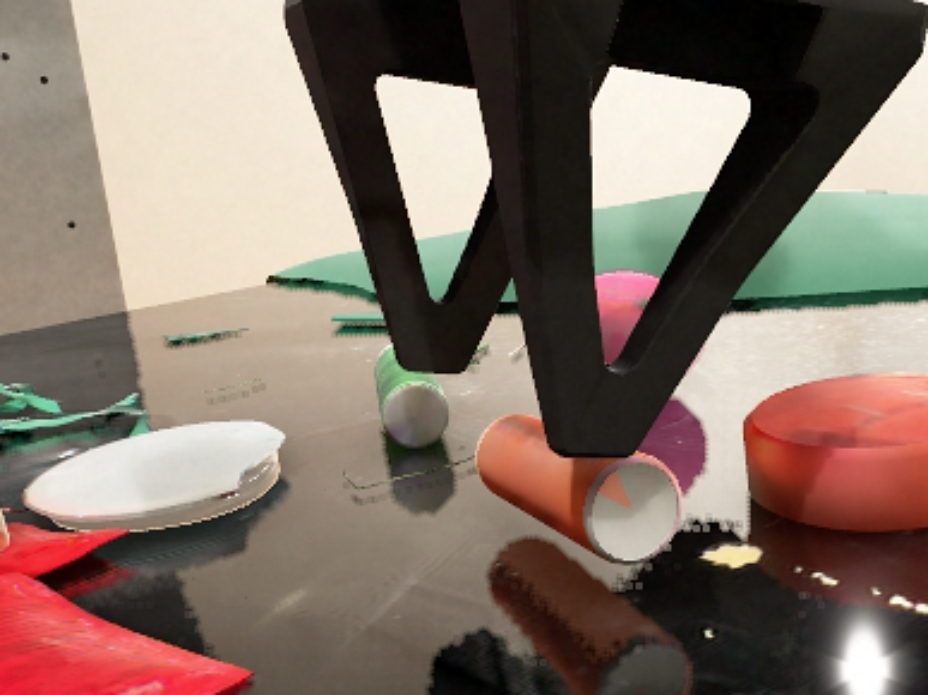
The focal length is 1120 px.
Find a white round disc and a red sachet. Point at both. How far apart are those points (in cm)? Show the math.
White round disc: at (202, 463), depth ≈ 27.2 cm
Red sachet: at (49, 693), depth ≈ 17.1 cm
Difference in the image plane ≈ 3.1 cm
Depth difference = 27.2 - 17.1 = 10.1 cm
Distance = √(difference in the image plane² + depth difference²) = √(3.1² + 10.1²) = 10.6 cm
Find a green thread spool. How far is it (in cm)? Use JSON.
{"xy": [416, 427], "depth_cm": 28.8}
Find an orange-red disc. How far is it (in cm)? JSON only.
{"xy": [917, 437], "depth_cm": 21.2}
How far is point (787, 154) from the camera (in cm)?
16.3
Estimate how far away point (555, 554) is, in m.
0.218
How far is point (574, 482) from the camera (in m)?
0.192
